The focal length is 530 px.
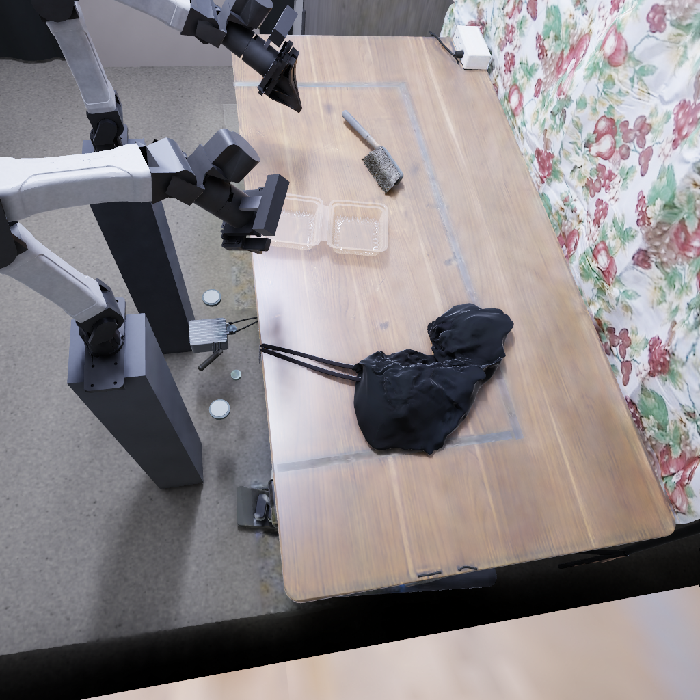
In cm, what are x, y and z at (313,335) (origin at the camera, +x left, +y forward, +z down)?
(7.6, 110.6, -3.0)

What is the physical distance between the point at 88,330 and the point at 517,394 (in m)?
0.823

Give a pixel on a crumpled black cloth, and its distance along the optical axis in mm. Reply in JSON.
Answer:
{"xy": [392, 411], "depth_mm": 977}

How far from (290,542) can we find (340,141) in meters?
0.981

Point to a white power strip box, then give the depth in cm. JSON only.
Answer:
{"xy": [476, 55], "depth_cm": 153.1}

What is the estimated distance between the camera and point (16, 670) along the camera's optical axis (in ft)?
4.926

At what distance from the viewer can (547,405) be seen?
1.093m

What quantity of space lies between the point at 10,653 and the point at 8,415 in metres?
0.733

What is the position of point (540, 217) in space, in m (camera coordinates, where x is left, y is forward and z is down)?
(-0.474, 1.332, -0.331)

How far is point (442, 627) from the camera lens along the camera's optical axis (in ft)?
5.492

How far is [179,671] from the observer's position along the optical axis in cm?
154.4

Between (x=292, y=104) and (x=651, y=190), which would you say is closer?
(x=651, y=190)

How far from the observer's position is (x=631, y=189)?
3.518 feet

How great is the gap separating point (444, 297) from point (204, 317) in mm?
1185

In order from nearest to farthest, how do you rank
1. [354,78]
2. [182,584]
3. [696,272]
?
[696,272]
[354,78]
[182,584]

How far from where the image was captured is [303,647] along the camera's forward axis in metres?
1.607

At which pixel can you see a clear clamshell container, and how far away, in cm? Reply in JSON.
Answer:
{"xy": [307, 212], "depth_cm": 124.4}

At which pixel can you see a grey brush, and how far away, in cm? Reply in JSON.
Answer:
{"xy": [392, 175], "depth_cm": 129.1}

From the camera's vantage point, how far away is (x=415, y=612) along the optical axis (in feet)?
5.531

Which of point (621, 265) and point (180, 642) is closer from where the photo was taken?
point (621, 265)

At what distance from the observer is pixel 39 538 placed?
5.451 ft
